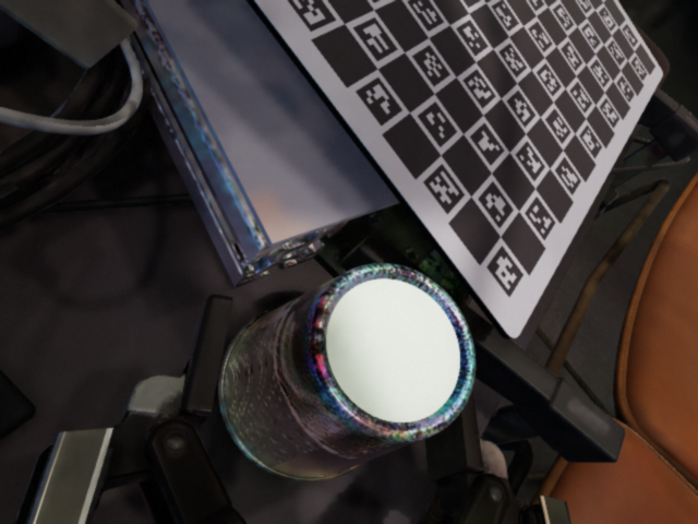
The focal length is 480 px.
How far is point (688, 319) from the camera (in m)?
0.360
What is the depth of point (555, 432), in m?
0.197
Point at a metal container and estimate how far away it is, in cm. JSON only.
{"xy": [299, 421], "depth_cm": 14.0}
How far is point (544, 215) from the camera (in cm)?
21.2
